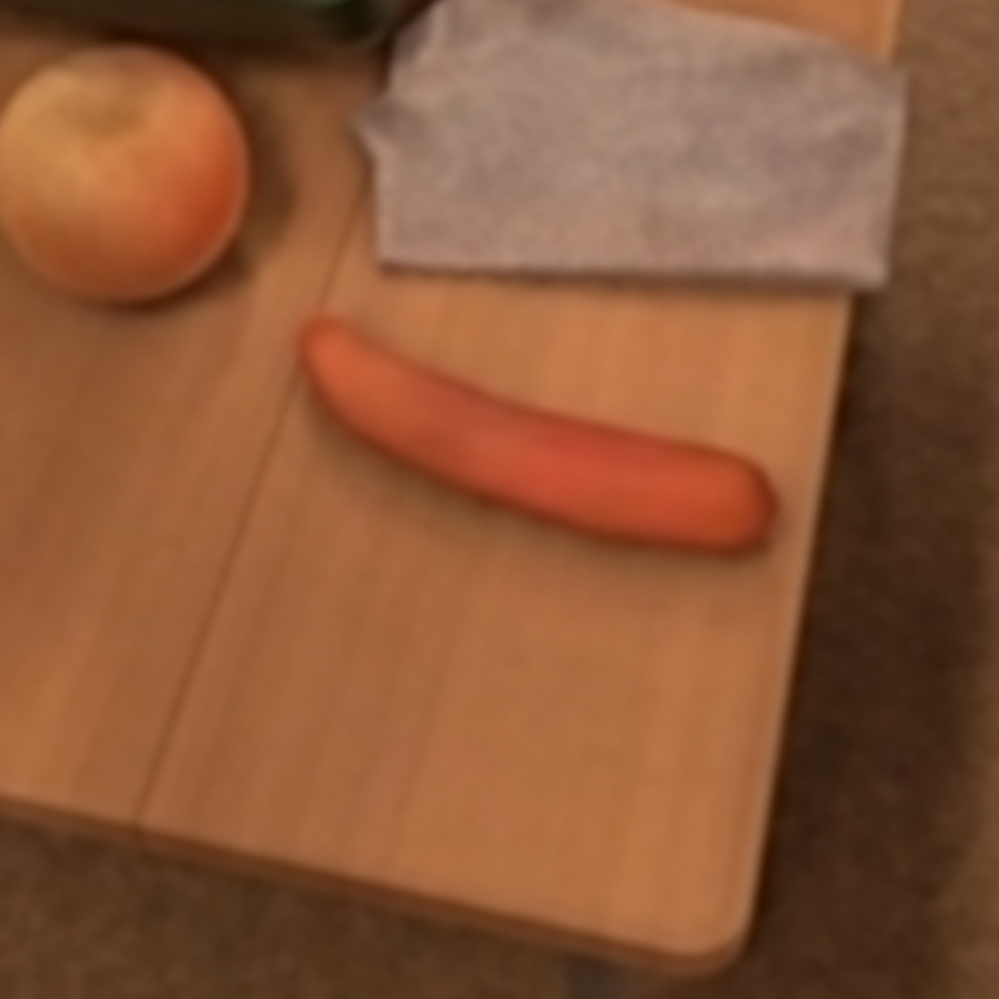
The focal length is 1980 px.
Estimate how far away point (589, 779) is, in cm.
46.0
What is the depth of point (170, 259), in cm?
53.1
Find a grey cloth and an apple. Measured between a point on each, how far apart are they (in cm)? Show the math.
Grey cloth: pixel (760, 170), depth ≈ 55.9 cm
Apple: pixel (127, 219), depth ≈ 51.9 cm
Offset in the image plane ≈ 17.5 cm
Depth offset = 55.9 − 51.9 = 4.0 cm
Total distance = √(offset in the image plane² + depth offset²) = √(17.5² + 4.0²) = 18.0 cm
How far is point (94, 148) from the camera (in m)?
0.52
